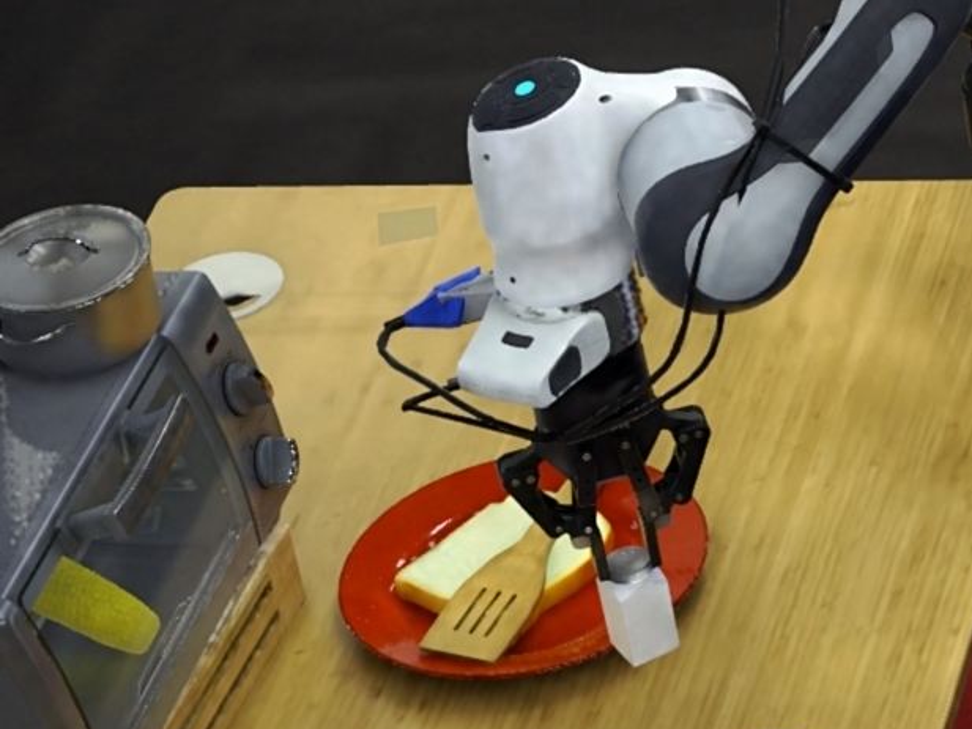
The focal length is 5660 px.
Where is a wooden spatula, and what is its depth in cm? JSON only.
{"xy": [522, 581], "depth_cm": 385.0}
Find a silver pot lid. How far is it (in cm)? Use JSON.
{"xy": [52, 263], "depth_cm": 375.0}
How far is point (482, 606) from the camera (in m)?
3.836
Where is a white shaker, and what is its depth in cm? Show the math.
Position in the image: (649, 599)
Edges: (606, 623), (672, 610)
Size in pixels = √((672 − 606)² + (623 − 610)²) = 67 px
Real size ≈ 4.5 cm
Distance from the camera = focal length × real size / size in pixels = 5660 × 4.5 / 67 = 380.1 cm
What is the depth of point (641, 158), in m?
3.368
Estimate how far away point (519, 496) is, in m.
3.513
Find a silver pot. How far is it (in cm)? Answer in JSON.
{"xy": [71, 328], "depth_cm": 371.3}
